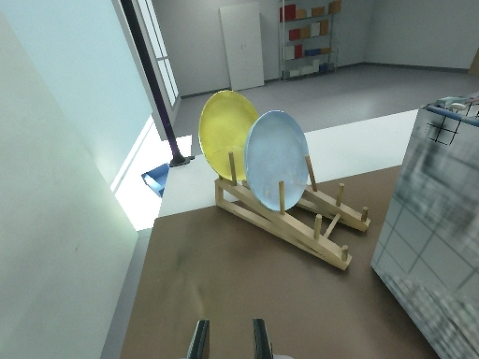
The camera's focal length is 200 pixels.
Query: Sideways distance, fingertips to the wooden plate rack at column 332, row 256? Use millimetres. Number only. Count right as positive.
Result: 153
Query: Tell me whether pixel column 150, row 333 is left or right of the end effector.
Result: left
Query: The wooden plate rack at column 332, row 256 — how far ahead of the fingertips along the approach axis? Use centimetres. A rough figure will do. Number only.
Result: 20
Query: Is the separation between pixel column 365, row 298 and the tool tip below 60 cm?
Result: yes
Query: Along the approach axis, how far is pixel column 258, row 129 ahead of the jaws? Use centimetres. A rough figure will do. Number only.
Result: 20
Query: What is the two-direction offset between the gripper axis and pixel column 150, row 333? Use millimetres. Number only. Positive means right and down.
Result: [-124, 103]
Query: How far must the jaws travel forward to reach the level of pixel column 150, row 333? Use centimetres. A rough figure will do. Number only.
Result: 18
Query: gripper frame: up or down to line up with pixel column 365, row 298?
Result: down
